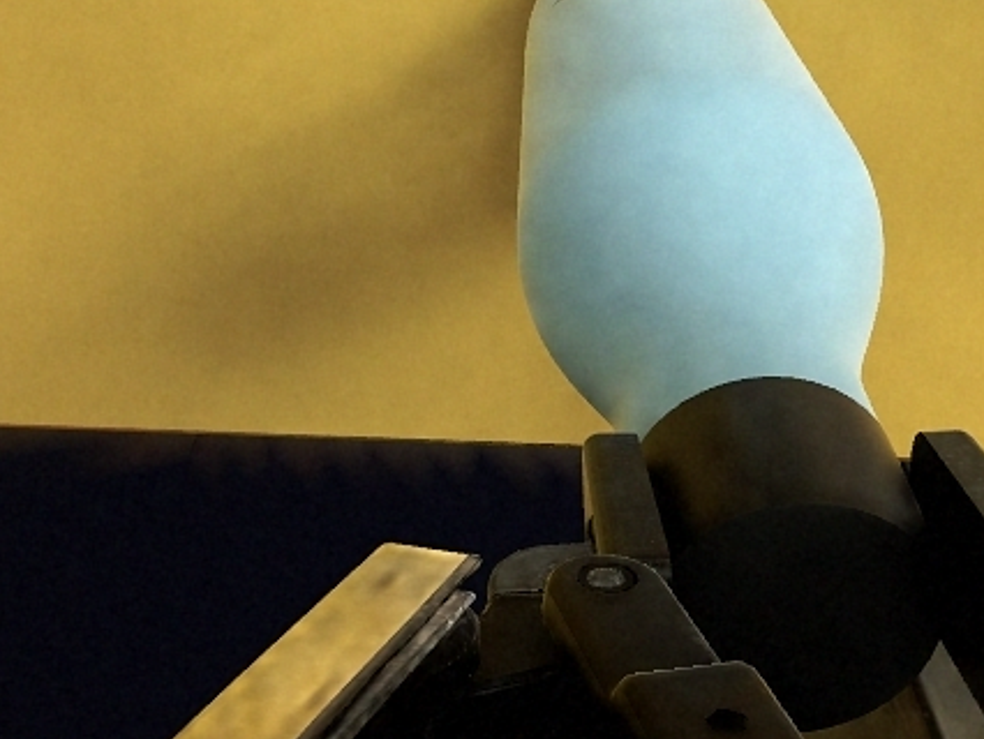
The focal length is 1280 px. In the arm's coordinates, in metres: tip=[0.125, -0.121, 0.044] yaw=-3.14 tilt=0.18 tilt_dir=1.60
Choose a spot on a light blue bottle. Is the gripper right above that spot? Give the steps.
Light blue bottle: pixel (659, 294)
Going straight down, the gripper lands at: (758, 475)
Gap right in the image ~ -0.011 m
Gap up in the image ~ 0.013 m
Image right, in the arm's axes = (cos(yaw), sin(yaw)) = (cos(-3.14), sin(-3.14)) = (-1.000, -0.002)
Image up, in the arm's axes = (-sin(yaw), cos(yaw)) = (0.002, -1.000)
Move = gap right * image right + gap up * image up = -0.011 * (-1.000, -0.002) + 0.013 * (0.002, -1.000) = (0.011, -0.013) m
New position = tip + move = (0.125, -0.121) + (0.011, -0.013) = (0.136, -0.134) m
Distance to move = sqrt(0.011**2 + (-0.013)**2) = 0.017 m
Lined up (within 0.02 m)? 0.017 < 0.02, so yes
